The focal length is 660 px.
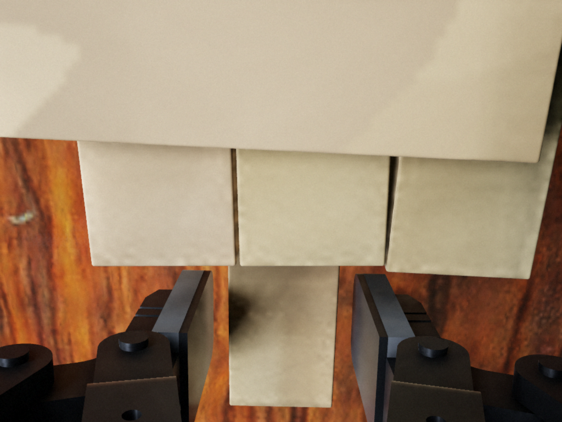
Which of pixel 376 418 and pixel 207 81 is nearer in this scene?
pixel 207 81

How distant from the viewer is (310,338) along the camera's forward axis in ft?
0.496

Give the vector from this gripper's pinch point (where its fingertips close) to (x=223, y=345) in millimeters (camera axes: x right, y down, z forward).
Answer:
(-21, 23, 86)

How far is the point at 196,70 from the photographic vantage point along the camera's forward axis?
0.280ft

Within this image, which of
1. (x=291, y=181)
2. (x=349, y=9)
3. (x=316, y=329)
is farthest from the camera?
(x=316, y=329)

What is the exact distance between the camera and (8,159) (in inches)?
8.46

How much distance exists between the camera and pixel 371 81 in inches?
3.37

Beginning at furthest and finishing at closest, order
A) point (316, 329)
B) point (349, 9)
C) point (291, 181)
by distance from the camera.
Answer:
1. point (316, 329)
2. point (291, 181)
3. point (349, 9)

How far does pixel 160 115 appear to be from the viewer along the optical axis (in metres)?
0.087

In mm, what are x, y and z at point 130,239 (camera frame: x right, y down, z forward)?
(-25, 5, 110)

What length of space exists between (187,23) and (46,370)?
0.194 feet

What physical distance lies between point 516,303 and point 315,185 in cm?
15.0

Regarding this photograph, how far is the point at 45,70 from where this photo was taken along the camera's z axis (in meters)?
0.085

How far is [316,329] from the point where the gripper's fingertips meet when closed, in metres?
0.008

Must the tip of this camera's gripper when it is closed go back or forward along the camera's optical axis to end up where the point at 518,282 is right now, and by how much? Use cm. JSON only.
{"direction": "forward", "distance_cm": 7.6}

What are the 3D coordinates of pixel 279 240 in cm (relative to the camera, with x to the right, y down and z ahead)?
(0.0, 0.5, 11.0)

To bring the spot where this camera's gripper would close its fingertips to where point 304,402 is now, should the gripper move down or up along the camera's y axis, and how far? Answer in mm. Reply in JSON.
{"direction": "down", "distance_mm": 20}

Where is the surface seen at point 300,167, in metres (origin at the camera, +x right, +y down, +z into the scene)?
(0.003, -0.007, 0.105)

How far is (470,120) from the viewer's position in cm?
8.7

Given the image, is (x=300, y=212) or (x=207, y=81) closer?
(x=207, y=81)

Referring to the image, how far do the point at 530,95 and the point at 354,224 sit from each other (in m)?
0.035

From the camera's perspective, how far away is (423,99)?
8.6 cm

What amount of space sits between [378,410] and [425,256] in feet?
0.107

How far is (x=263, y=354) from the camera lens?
153 millimetres

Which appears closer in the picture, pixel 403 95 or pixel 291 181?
pixel 403 95

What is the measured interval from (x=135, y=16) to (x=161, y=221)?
0.037 metres

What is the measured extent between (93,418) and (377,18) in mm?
61
